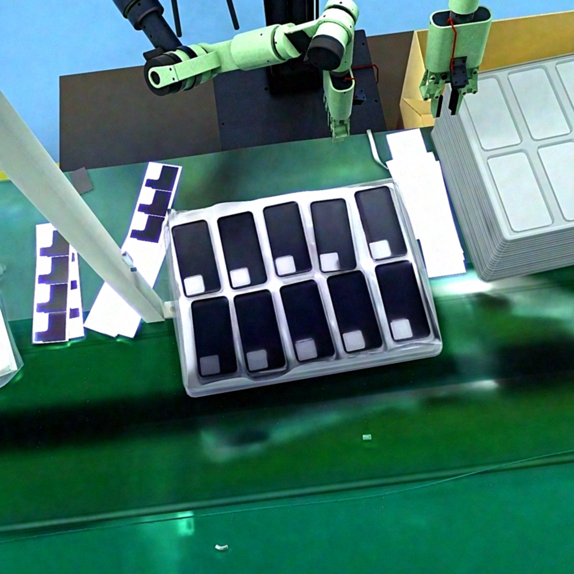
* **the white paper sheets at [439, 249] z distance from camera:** 143 centimetres
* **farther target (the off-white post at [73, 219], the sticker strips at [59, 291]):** the sticker strips
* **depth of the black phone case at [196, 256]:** 140 centimetres
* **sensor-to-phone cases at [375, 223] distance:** 141 centimetres
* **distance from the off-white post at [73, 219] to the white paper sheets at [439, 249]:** 82 centimetres
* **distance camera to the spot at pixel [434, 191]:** 147 centimetres
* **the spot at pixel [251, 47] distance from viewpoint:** 111 centimetres
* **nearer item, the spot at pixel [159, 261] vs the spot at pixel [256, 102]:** the spot at pixel [159, 261]
